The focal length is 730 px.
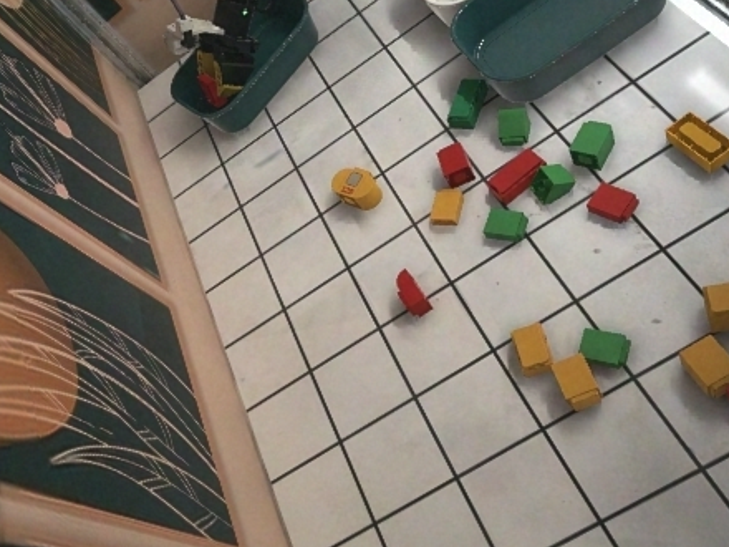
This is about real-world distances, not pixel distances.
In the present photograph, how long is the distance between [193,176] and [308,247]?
0.916ft

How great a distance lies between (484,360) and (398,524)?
0.642 feet

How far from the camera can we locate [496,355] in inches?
31.87

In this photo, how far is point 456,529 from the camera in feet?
2.449

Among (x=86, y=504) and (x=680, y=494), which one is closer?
(x=86, y=504)

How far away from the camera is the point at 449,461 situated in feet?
2.555

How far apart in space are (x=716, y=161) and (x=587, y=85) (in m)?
0.193

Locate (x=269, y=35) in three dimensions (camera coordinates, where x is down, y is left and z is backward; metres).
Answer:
(-0.394, 0.159, -1.204)

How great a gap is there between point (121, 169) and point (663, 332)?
71.7 cm

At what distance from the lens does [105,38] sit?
123.6cm

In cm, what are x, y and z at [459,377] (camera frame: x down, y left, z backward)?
(11.3, -10.2, -81.5)

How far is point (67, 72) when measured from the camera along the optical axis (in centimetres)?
104.3

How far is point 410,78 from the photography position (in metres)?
1.038

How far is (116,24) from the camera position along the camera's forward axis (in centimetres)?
126.4

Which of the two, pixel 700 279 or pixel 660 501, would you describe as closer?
pixel 660 501

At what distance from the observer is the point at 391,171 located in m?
0.979

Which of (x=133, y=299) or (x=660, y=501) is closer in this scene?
(x=660, y=501)

